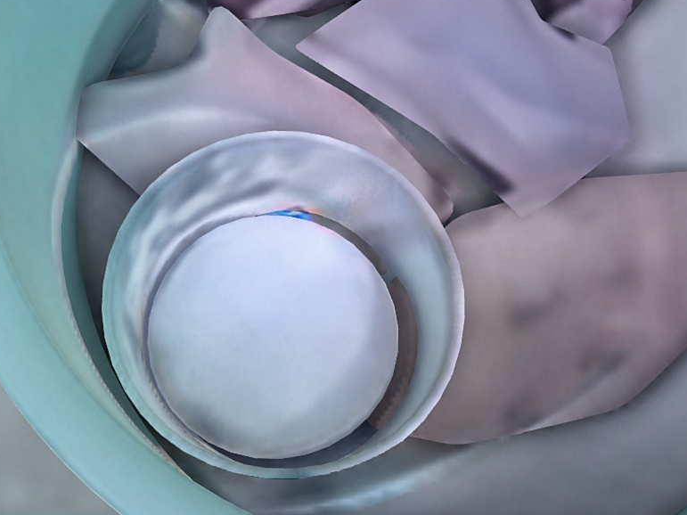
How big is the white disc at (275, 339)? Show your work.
Real size ≈ 8.2 cm
Edges: (159, 286), (386, 389)
Size in the image = √((386 - 159)² + (389 - 286)²) = 249 px
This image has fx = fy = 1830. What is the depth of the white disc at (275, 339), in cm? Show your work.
Distance from the camera = focal length · real size / size in the image = 1830 · 8.2 / 249 = 60.3 cm
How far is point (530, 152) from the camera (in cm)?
62.9
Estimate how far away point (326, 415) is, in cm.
58.7
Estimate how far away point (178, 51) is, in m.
0.671
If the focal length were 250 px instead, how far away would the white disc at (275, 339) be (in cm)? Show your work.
Distance from the camera = focal length · real size / size in the image = 250 · 8.2 / 249 = 8.2 cm
